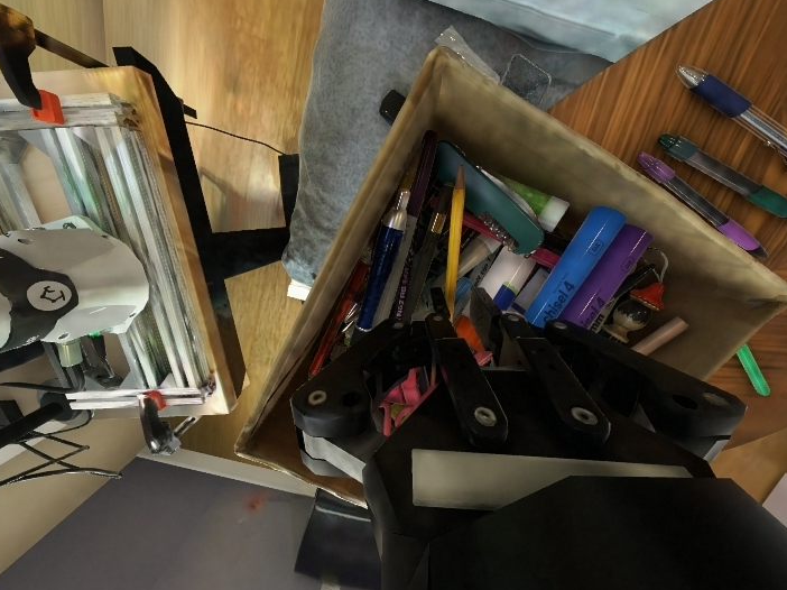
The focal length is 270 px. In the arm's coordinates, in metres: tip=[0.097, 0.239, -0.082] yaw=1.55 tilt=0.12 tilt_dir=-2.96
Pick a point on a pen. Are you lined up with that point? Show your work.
Pen: at (644, 158)
Where the gripper would land: (453, 298)
Gap right in the image ≈ 0.143 m
Gap up in the image ≈ 0.093 m
Image right, in the arm's axes = (cos(yaw), sin(yaw)) = (cos(1.55), sin(1.55)) = (0.021, 1.000)
Image up, in the arm's axes = (-sin(yaw), cos(yaw)) = (-1.000, 0.021)
Move = gap right · image right + gap up · image up = 0.143 · (0.021, 1.000) + 0.093 · (-1.000, 0.021) = (-0.090, 0.145) m
Goal = tip + move = (0.097, 0.239) + (-0.090, 0.145) = (0.007, 0.384) m
Distance to move = √((-0.090)² + 0.145²) = 0.171 m
Lined up (within 0.02 m)? 0.171 ≥ 0.02, so no
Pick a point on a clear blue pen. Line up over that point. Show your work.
Clear blue pen: at (739, 107)
Where the gripper would land: (453, 298)
Gap right in the image ≈ 0.196 m
Gap up in the image ≈ 0.125 m
Image right, in the arm's axes = (cos(yaw), sin(yaw)) = (cos(1.55), sin(1.55)) = (0.021, 1.000)
Image up, in the arm's axes = (-sin(yaw), cos(yaw)) = (-1.000, 0.021)
Move = gap right · image right + gap up · image up = 0.196 · (0.021, 1.000) + 0.125 · (-1.000, 0.021) = (-0.121, 0.199) m
Goal = tip + move = (0.097, 0.239) + (-0.121, 0.199) = (-0.024, 0.438) m
Distance to move = √((-0.121)² + 0.199²) = 0.233 m
Lined up before the move (within 0.02 m)? 0.233 ≥ 0.02, so no
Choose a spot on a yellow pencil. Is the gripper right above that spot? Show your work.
Yellow pencil: at (456, 232)
Where the gripper would land: (453, 298)
Gap right in the image ≈ -0.001 m
Gap up in the image ≈ 0.042 m
Image right, in the arm's axes = (cos(yaw), sin(yaw)) = (cos(1.55), sin(1.55)) = (0.021, 1.000)
Image up, in the arm's axes = (-sin(yaw), cos(yaw)) = (-1.000, 0.021)
Move = gap right · image right + gap up · image up = -0.001 · (0.021, 1.000) + 0.042 · (-1.000, 0.021) = (-0.042, 0.000) m
Goal = tip + move = (0.097, 0.239) + (-0.042, 0.000) = (0.055, 0.239) m
Distance to move = √((-0.042)² + 0.000²) = 0.042 m
Lined up (within 0.02 m)? 0.042 ≥ 0.02, so no
